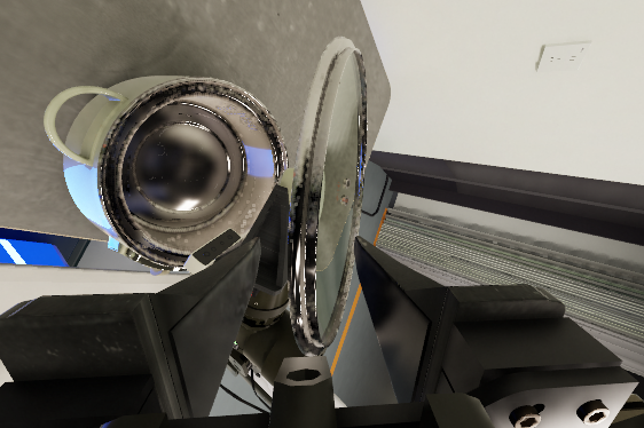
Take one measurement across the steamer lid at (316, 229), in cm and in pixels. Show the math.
Real span: about 16.6 cm
Opposite edges: (305, 355), (334, 37)
Span in the image = sqrt((334 - 305)^2 + (355 - 37)^2) = 319 px
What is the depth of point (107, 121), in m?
0.22
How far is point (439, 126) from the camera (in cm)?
111.3
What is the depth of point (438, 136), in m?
1.20
